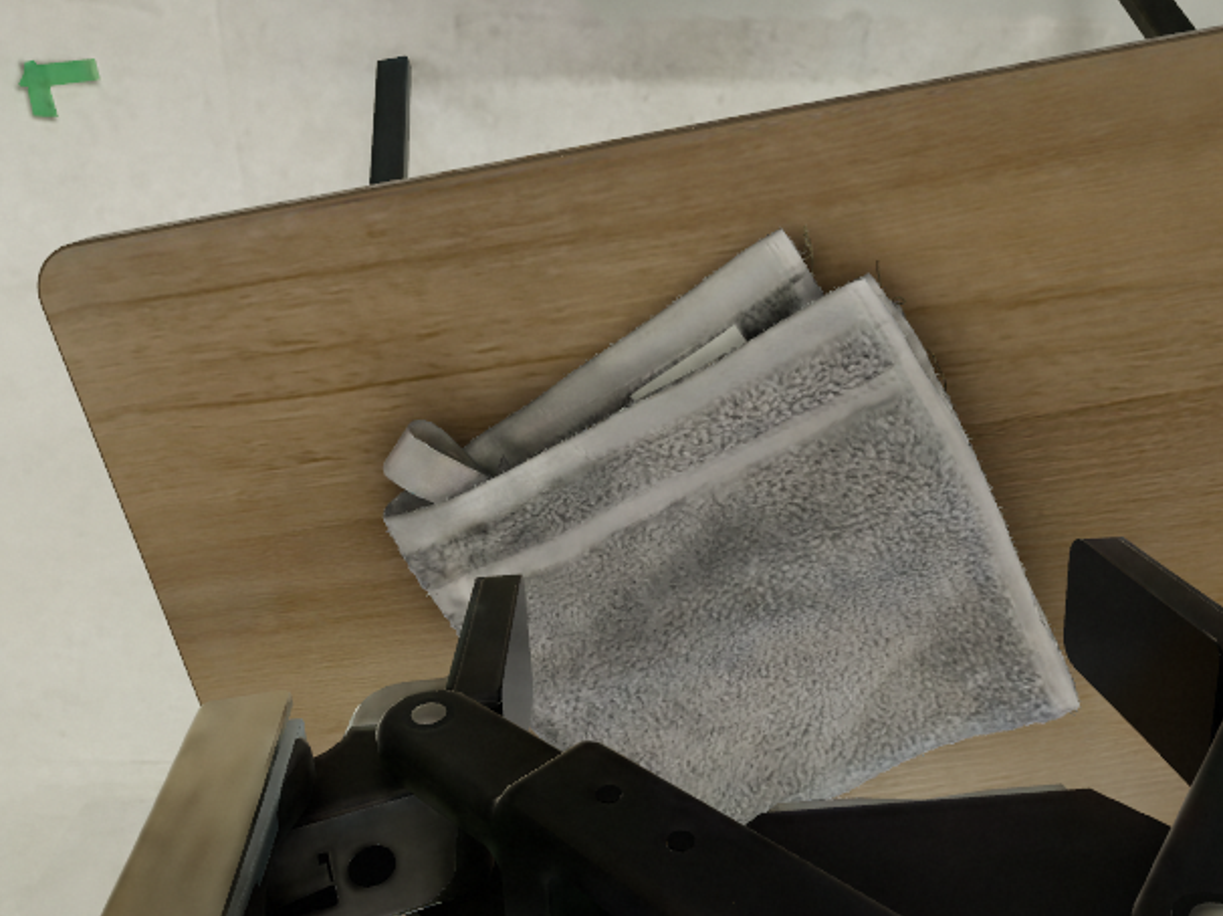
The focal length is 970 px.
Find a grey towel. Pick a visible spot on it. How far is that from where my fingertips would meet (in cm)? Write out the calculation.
Where the fingertips would meet: at (776, 566), depth ≈ 17.0 cm
Grey towel: at (828, 596), depth ≈ 31.4 cm
Forward = object depth - fingertip depth = 31.4 - 17.0 = 14.4 cm
Right of the fingertips ≈ 4.3 cm
Down from the fingertips ≈ 2.7 cm
Straight-line distance = √(forward² + right² + down²) = √(14.4² + 4.3² + 2.7²) = 15.3 cm
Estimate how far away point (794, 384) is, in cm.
29.4
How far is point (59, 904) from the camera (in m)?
1.327
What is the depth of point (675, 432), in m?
0.301
